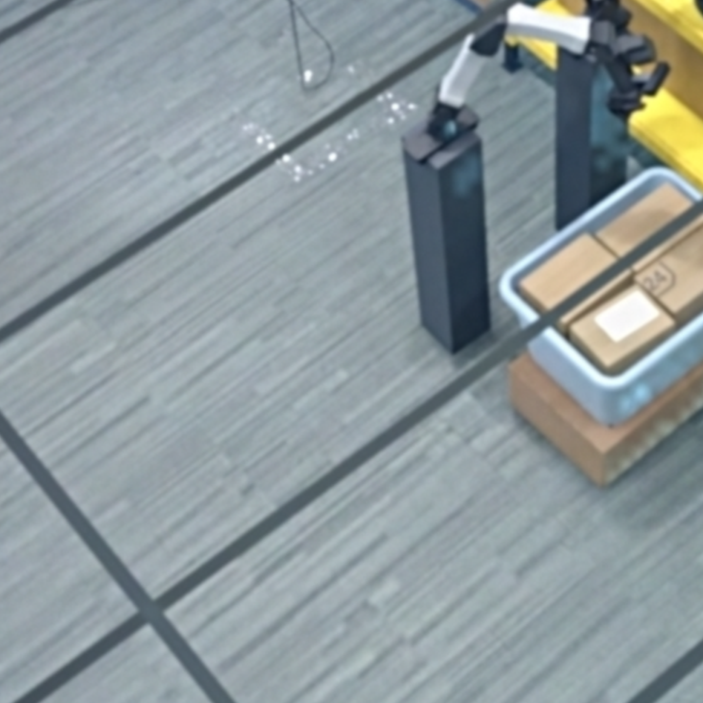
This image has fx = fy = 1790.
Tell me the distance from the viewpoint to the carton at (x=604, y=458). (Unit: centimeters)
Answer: 454 centimeters
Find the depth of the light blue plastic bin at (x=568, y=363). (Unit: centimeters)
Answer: 442 centimeters
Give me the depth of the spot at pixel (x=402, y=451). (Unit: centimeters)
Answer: 480 centimeters
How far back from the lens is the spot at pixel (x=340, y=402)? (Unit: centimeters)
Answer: 490 centimeters
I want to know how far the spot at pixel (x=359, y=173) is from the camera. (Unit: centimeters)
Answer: 532 centimeters
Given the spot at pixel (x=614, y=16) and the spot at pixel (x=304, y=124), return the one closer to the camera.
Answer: the spot at pixel (x=614, y=16)
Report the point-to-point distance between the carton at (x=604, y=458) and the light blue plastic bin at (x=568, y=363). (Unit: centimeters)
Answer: 29 centimeters
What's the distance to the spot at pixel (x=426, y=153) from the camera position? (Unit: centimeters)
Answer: 425 centimeters
